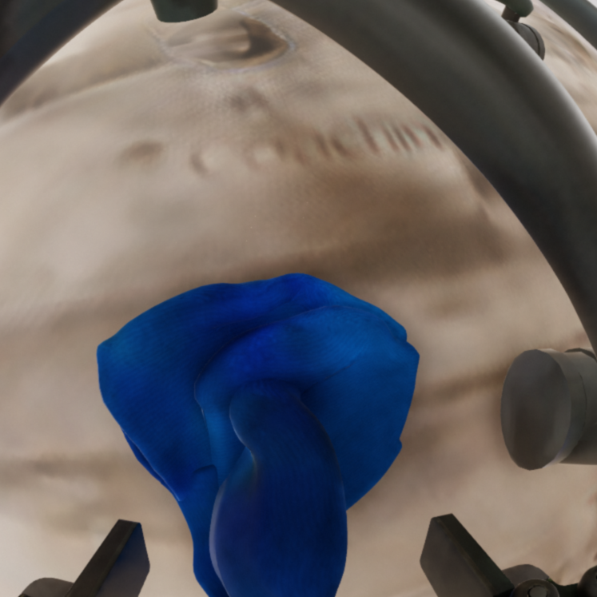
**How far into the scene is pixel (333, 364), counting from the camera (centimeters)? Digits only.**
12.7

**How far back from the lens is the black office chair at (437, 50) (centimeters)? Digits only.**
6.8

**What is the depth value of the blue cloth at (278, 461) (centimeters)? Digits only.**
8.5

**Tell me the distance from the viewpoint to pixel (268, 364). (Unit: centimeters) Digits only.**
11.7

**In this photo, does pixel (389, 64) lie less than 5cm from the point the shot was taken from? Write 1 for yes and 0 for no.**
0

